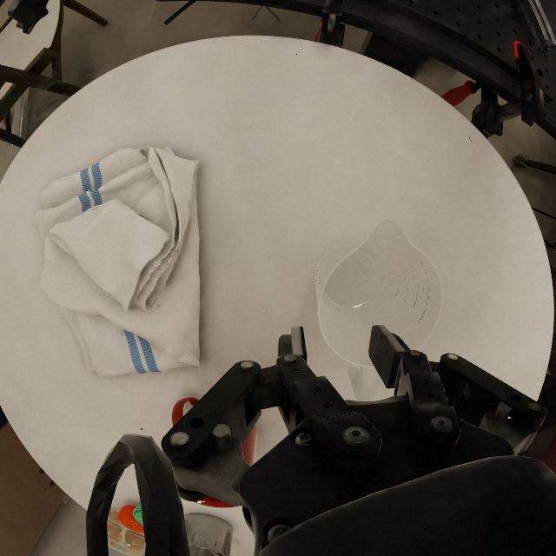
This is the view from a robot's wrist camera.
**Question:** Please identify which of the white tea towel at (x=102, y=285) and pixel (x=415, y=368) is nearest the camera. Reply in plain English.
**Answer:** Between the white tea towel at (x=102, y=285) and pixel (x=415, y=368), the one closer to the camera is pixel (x=415, y=368).

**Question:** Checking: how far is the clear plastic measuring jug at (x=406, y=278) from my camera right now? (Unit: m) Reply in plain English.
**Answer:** The camera is separated from the clear plastic measuring jug at (x=406, y=278) by 0.210 metres.

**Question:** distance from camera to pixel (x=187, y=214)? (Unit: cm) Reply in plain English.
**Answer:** The camera is separated from pixel (x=187, y=214) by 21.0 centimetres.

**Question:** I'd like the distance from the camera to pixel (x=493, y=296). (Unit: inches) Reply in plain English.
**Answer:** In camera coordinates, pixel (x=493, y=296) has a depth of 9.8 inches.

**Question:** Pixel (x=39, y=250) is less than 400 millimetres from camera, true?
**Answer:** Yes.

